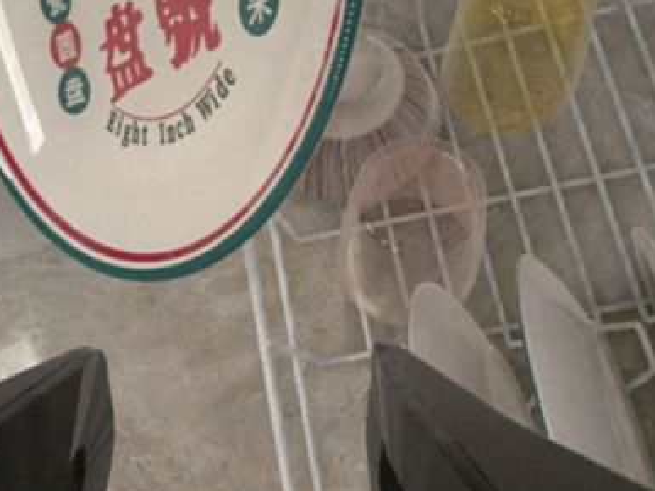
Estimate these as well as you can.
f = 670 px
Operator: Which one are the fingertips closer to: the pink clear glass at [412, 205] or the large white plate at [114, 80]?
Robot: The large white plate.
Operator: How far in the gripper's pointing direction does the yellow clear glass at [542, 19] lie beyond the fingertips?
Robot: Around 28.6 cm.
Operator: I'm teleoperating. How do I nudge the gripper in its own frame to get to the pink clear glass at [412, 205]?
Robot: 6.6 cm right, 5.7 cm down, 22.8 cm forward.
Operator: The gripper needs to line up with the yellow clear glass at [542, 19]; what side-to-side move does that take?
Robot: 13.3 cm right.
